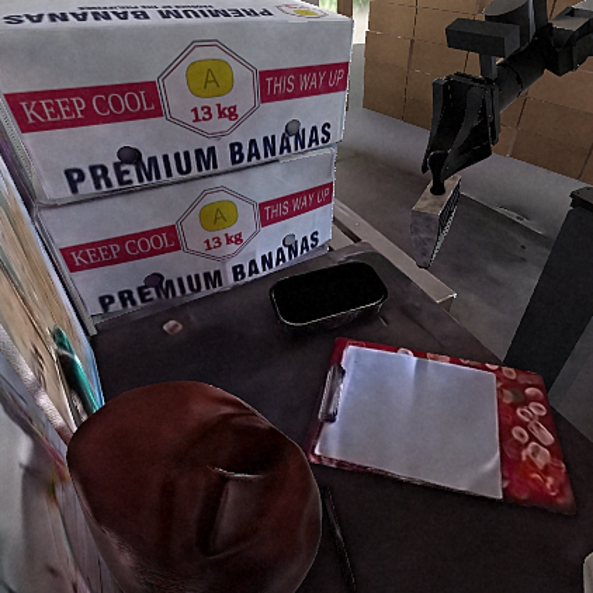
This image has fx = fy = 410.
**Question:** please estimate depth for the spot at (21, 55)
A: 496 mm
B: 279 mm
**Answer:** A

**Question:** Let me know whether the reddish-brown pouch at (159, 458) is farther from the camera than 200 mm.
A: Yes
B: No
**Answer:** A

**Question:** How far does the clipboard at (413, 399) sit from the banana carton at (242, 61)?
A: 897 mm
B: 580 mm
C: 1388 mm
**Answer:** B

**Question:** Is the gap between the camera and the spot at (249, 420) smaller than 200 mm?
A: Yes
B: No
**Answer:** B

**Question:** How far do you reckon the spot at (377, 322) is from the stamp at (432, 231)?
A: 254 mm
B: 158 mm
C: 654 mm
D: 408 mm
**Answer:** A

